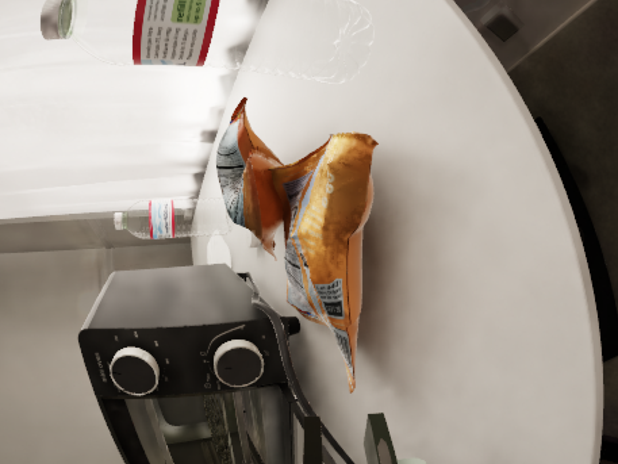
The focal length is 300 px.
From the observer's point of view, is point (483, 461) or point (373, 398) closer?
point (483, 461)

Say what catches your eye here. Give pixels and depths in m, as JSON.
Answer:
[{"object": "orange snack bag", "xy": [319, 179], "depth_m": 0.158}, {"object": "black power cord", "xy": [300, 398], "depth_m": 0.159}, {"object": "clear water bottle", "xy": [318, 35], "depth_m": 0.139}]

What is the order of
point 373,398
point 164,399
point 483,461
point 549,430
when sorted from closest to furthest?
1. point 549,430
2. point 483,461
3. point 373,398
4. point 164,399

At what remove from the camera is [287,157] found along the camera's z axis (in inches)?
11.19

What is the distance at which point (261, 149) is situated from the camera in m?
0.246

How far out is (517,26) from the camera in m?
0.470

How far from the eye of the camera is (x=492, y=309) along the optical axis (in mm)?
109

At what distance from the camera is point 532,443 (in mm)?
82

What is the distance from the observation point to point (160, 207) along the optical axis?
42.0cm

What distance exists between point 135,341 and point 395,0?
1.007 ft

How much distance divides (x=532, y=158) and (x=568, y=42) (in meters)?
0.862

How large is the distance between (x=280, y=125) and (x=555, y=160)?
0.718 m

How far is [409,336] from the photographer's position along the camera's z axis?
0.155 meters

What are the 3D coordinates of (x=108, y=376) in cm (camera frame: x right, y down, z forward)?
(-17.3, 12.6, 19.9)

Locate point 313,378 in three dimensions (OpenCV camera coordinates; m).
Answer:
(0.004, 0.139, 0.264)

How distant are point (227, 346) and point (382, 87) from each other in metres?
0.216

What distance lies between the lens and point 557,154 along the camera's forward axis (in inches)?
22.23
